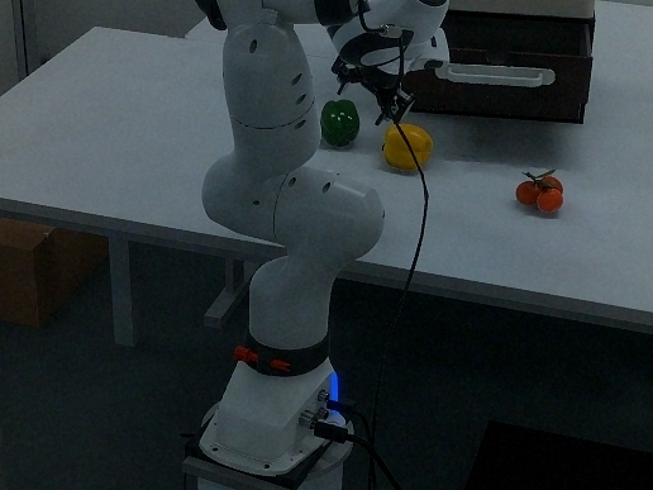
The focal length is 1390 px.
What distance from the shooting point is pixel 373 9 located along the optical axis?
2.00 m

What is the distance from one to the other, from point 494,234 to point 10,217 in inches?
33.03

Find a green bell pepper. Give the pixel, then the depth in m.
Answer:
(339, 112), 2.511 m

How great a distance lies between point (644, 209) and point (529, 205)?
0.19m

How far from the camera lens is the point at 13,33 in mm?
3670

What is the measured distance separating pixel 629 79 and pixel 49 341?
1484 millimetres

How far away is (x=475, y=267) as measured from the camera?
7.062 ft

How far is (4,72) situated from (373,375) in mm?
1302

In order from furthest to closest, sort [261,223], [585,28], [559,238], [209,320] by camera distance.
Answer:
[209,320] → [585,28] → [559,238] → [261,223]

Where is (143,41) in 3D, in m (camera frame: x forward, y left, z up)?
(2.972, 0.393, 0.438)

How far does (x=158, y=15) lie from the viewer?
3.61 meters

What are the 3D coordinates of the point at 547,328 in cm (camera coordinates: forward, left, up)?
(342.0, -54.3, -20.5)

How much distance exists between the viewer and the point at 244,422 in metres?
1.88

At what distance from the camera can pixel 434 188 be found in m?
2.39

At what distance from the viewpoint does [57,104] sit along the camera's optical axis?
2.67m

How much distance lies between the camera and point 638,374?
3255 mm

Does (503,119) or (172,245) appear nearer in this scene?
(172,245)

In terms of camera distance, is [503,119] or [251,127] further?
[503,119]
